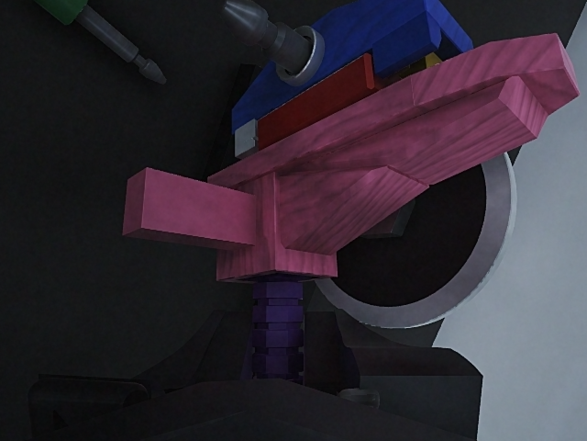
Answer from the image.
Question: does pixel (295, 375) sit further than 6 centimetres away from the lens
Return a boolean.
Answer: True

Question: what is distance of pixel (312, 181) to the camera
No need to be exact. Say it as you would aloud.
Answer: Eleven centimetres.

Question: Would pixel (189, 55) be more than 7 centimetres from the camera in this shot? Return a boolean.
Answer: True

